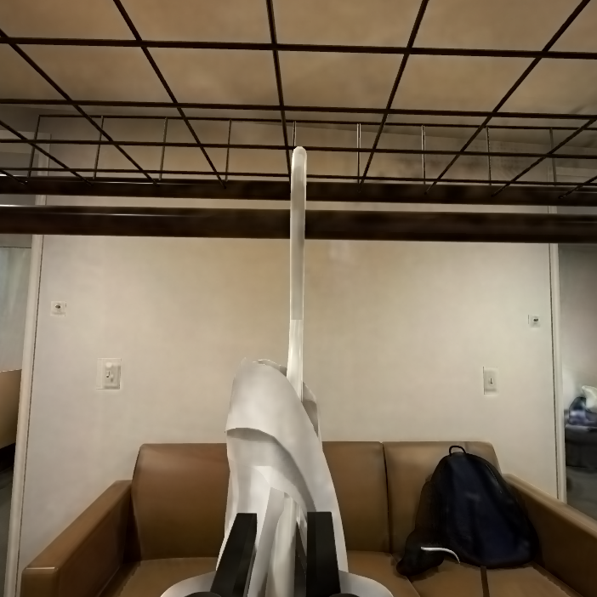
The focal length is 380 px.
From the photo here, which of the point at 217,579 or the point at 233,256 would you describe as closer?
the point at 217,579

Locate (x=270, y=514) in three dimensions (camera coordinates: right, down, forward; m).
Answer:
(-0.008, 0.061, 0.105)

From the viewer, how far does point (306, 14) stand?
141.0cm

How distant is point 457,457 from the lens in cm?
169.4

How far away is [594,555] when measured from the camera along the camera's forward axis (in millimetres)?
1297

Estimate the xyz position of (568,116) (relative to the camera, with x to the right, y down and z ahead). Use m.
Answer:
(0.141, -0.095, 0.196)

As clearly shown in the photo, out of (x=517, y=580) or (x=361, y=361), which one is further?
(x=361, y=361)

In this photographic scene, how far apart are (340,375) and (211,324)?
0.744 metres

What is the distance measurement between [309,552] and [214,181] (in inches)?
11.45

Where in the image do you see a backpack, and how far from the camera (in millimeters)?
[484,507], 1544 millimeters

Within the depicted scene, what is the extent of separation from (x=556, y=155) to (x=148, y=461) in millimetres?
1924

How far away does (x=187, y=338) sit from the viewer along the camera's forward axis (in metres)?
1.984

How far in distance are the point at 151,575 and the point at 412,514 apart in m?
1.138

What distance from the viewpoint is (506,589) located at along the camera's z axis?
53.14 inches

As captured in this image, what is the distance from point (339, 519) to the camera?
0.130m

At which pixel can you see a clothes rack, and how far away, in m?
(82, 224), 0.212 m

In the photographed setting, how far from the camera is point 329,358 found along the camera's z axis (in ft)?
6.661

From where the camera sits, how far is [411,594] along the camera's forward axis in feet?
4.418

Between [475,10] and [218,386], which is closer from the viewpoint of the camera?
[475,10]
